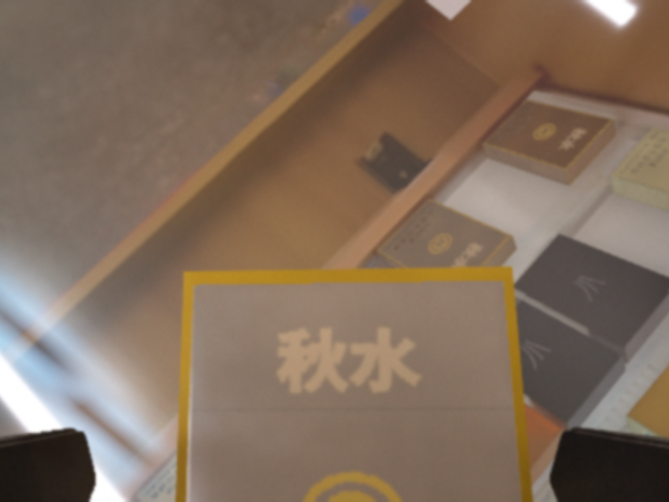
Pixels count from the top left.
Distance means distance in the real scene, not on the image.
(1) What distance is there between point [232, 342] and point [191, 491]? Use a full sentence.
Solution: In the real scene, point [232, 342] and point [191, 491] are separated by 2.7cm, point to point.
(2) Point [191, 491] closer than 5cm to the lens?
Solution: No.
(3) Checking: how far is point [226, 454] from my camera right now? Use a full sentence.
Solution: The distance from the camera to point [226, 454] comes out to 10.5cm.
